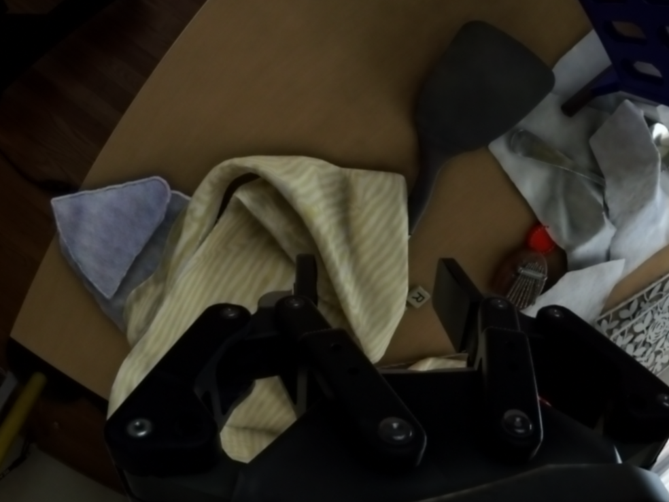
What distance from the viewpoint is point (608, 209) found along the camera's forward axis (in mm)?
386

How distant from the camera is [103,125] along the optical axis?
992mm

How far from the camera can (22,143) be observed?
3.197 ft

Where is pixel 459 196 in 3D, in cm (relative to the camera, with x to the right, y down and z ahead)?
(11.3, -4.9, 37.6)

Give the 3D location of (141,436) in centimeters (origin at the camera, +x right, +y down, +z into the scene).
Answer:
(-3.6, 3.5, 7.1)

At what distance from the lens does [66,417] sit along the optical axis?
57.48 inches

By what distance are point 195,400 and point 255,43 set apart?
0.293 meters

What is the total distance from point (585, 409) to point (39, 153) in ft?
4.282

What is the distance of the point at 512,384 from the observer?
85mm

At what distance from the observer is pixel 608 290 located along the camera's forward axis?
1.414ft

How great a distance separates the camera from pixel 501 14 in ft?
1.001

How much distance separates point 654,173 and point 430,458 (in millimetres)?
380

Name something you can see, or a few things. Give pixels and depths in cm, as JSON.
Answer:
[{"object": "small wooden kalimba", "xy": [515, 272], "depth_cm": 39.7}, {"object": "spatula", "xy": [483, 73], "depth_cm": 29.5}, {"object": "metal spoon", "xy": [665, 139], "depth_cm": 35.7}, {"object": "white floral box", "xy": [667, 322], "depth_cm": 44.5}]

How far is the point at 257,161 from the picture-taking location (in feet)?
1.016

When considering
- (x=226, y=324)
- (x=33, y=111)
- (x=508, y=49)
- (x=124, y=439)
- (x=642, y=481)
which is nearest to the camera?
(x=642, y=481)

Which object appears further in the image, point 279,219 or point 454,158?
point 454,158

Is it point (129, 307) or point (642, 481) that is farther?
point (129, 307)

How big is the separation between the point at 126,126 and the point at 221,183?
9.7 centimetres
